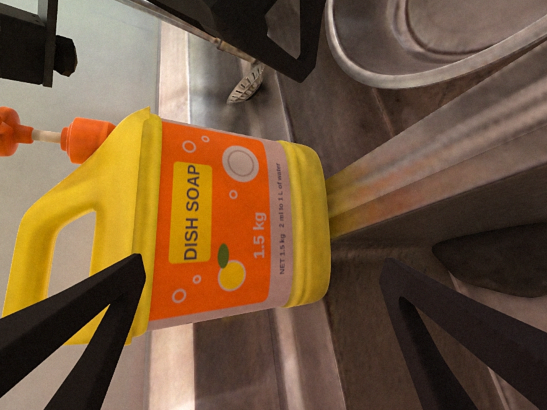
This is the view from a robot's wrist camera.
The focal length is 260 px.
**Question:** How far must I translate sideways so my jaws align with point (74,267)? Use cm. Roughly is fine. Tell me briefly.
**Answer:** That's 20cm left.

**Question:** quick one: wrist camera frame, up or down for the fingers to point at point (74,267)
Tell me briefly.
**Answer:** Needs to go down.

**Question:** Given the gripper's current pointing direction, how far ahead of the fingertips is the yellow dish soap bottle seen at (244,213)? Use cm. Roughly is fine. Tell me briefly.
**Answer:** 8cm along the approach axis.

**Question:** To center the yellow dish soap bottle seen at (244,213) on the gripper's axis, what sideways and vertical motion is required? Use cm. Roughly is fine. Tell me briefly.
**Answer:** The gripper should go 1cm left and 3cm down.

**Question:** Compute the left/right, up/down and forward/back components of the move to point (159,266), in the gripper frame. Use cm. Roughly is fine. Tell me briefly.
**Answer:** Go 6cm left, 4cm down and 4cm forward.

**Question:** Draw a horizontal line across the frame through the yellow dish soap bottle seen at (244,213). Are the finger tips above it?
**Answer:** No.

